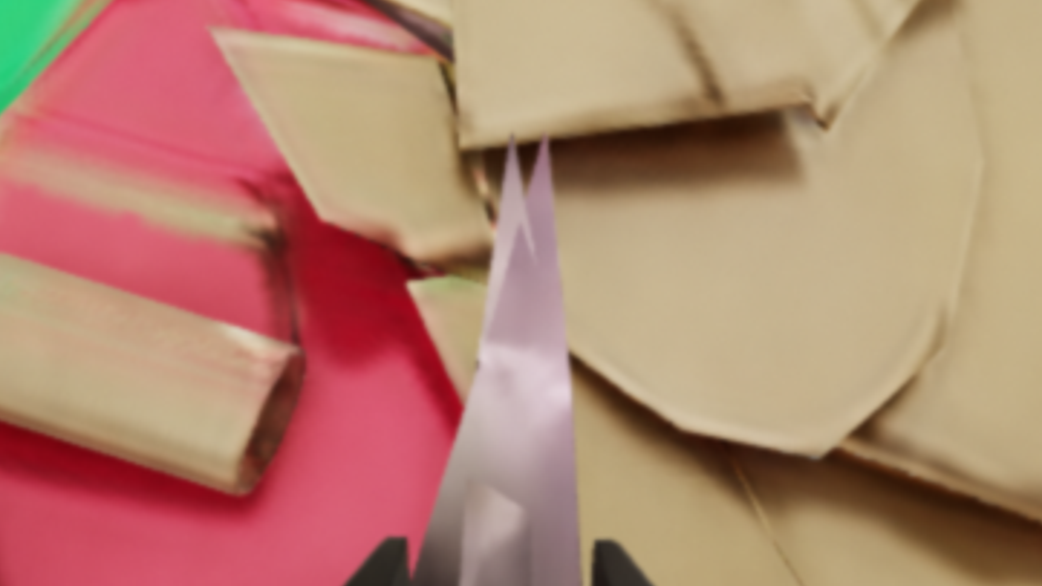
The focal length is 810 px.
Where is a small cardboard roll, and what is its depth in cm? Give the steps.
Location: (15, 356)
Edges: (81, 447), (130, 294)
Apparent size = √((130 − 81)² + (447 − 294)²) = 161 px
Actual size ≈ 3.3 cm
Depth = focal length × actual size / apparent size = 810 × 3.3 / 161 = 16.6 cm
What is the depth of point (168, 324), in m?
0.169
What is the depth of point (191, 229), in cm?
20.9
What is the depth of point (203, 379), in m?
0.162
